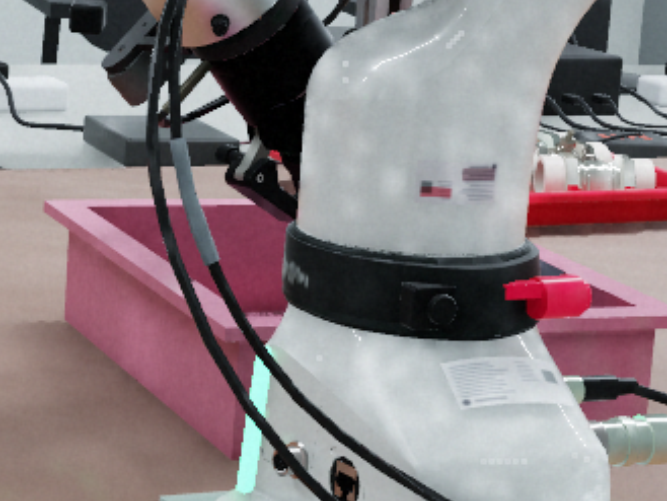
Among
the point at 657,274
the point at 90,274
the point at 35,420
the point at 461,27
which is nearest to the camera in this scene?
the point at 461,27

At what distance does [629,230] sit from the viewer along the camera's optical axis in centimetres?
208.2

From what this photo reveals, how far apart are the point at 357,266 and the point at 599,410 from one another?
34.1cm

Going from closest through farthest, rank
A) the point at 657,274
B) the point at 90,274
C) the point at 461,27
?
1. the point at 461,27
2. the point at 90,274
3. the point at 657,274

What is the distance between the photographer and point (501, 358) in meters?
1.113

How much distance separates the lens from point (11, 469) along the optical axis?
128.5cm

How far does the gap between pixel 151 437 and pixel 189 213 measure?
36.0 centimetres

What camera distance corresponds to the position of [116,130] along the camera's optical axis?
2.306 m

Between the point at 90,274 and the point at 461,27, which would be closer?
the point at 461,27

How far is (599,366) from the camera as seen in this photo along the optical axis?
140.9 cm

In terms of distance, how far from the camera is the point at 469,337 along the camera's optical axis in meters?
1.113

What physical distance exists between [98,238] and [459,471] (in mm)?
487

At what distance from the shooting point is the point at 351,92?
1.117 metres

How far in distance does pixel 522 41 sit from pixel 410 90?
0.056 metres

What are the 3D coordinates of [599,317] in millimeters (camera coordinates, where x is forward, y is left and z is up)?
(1386, -151, -38)

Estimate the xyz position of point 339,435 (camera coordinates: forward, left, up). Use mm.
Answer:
(1044, -3, -79)

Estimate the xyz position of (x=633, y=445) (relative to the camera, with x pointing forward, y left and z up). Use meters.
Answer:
(1.166, -0.143, -0.093)

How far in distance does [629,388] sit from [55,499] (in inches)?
11.69

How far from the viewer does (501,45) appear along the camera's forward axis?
110.4 cm

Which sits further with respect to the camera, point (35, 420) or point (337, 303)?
point (35, 420)

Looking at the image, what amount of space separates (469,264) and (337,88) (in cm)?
10.2

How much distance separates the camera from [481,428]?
3.563 feet

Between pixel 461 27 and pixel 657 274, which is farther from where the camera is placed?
pixel 657 274
